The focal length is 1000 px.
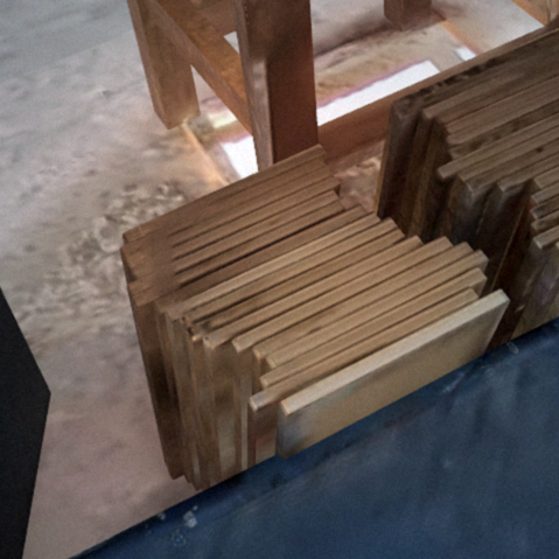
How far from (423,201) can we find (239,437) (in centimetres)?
16.5

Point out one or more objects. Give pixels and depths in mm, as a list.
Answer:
- brown wooden slat [328, 266]: 448 mm
- dark brown board [393, 163]: 539 mm

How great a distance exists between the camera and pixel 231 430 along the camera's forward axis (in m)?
0.52

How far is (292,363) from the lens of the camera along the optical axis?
1.367 ft

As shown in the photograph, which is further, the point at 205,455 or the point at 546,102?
the point at 205,455

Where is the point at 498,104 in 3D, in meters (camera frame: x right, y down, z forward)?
(0.110, -0.088, 0.505)

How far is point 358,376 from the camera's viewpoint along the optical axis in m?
0.41

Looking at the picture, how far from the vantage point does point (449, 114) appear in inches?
19.82

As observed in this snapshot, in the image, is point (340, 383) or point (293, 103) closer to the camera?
point (340, 383)

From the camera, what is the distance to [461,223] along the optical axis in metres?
0.50

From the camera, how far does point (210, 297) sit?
1.456 feet

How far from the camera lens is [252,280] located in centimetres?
44.8

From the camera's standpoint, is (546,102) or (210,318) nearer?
(210,318)

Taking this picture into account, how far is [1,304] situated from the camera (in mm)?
619

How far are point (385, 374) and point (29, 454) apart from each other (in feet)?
1.06

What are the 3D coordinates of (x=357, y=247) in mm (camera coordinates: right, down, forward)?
(35, -14, 453)

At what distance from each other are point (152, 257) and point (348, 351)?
10.6 cm

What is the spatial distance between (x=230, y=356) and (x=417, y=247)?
0.318 feet
